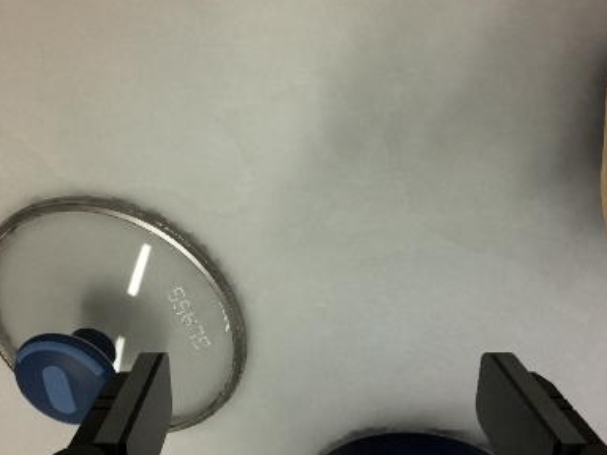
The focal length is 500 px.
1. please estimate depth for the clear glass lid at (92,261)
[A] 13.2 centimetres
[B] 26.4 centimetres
[B]
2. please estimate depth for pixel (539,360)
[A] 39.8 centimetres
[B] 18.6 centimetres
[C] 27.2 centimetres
[C]
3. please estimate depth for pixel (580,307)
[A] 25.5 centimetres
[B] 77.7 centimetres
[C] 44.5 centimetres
[A]
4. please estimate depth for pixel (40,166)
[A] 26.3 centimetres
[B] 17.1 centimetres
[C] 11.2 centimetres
[A]
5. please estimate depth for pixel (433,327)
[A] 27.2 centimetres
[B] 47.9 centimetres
[A]
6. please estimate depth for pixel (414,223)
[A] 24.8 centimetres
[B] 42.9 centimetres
[A]
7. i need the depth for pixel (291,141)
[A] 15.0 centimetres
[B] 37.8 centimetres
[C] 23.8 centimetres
[C]
